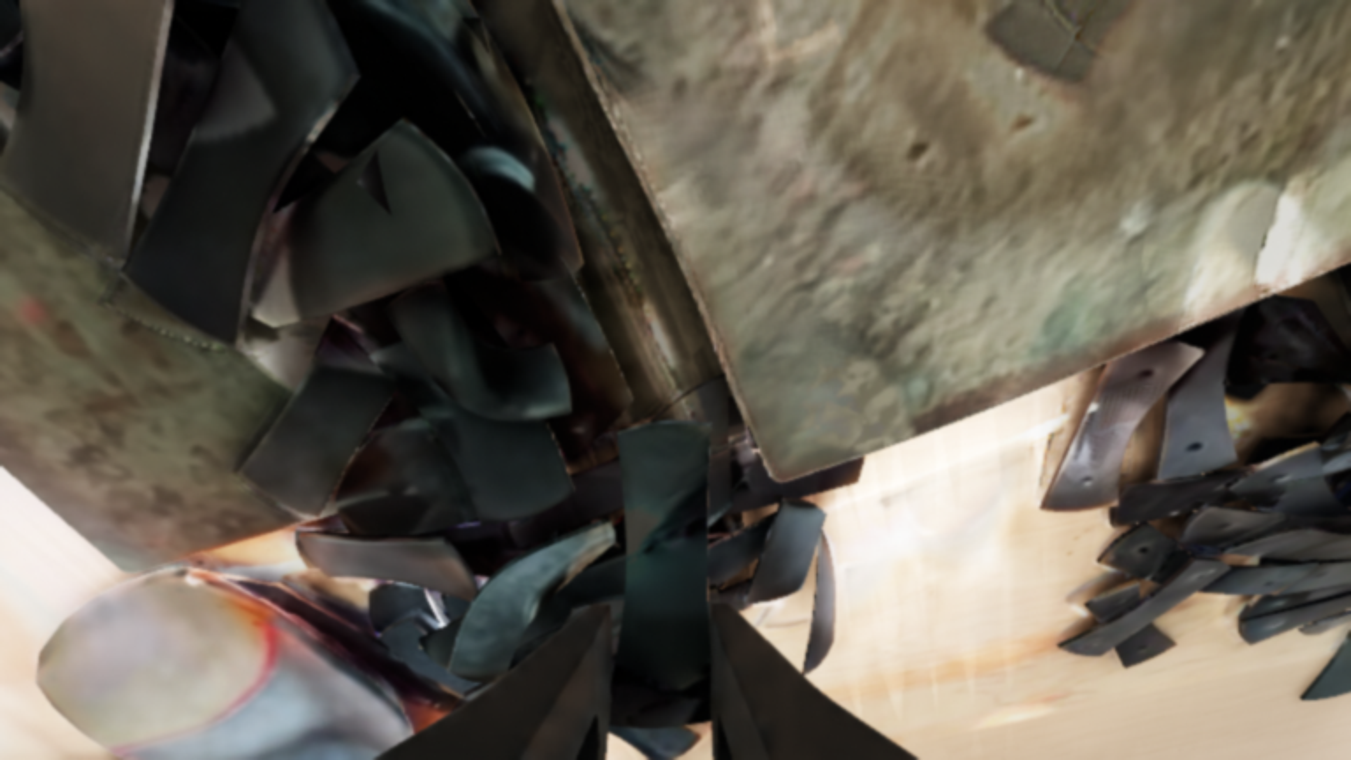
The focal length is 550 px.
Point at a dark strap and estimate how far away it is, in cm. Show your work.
Position in the image: (665, 569)
Edge pixels: (626, 573), (706, 575)
Span in the image = √((706 - 626)² + (575 - 573)²) = 80 px
Real span ≈ 1.1 cm
Distance from the camera = focal length · real span / span in the image = 550 · 1.1 / 80 = 7.6 cm
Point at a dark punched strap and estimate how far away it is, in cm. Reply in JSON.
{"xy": [1191, 577], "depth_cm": 17.2}
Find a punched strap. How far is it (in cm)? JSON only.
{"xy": [1093, 449], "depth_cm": 15.3}
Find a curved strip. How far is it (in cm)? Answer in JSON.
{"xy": [489, 618], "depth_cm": 12.6}
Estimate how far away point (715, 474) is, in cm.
13.2
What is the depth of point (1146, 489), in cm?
16.1
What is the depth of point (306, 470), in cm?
11.3
